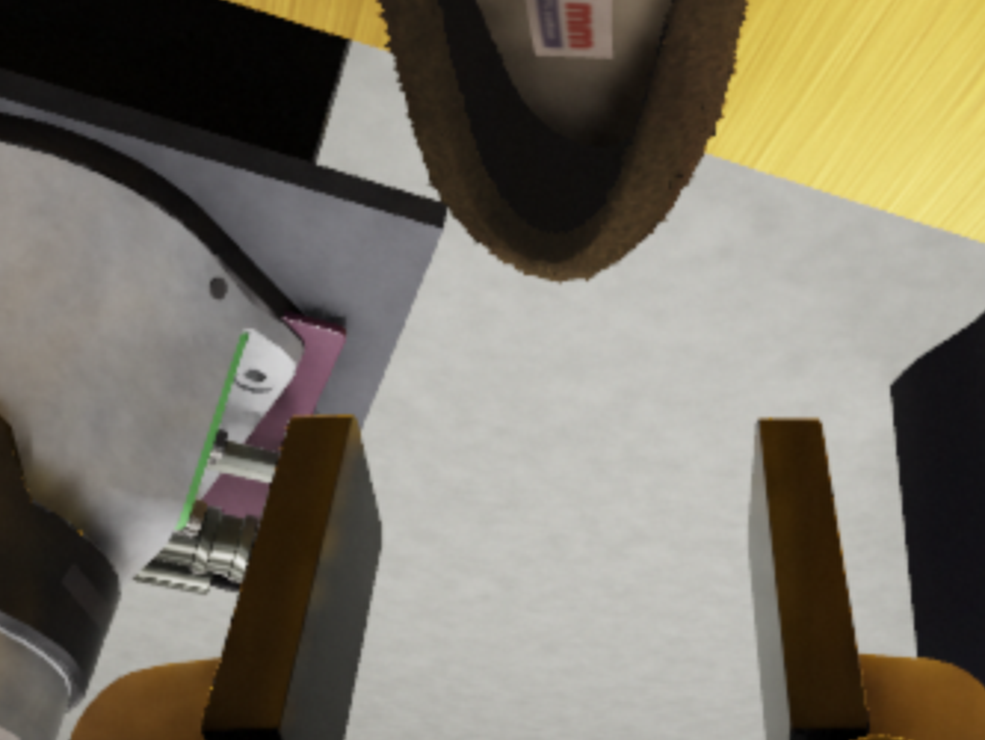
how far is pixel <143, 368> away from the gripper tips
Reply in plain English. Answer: It's 29.0 cm.
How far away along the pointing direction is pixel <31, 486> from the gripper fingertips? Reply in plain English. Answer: Approximately 13.3 cm.
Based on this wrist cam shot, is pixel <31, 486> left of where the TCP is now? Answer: yep
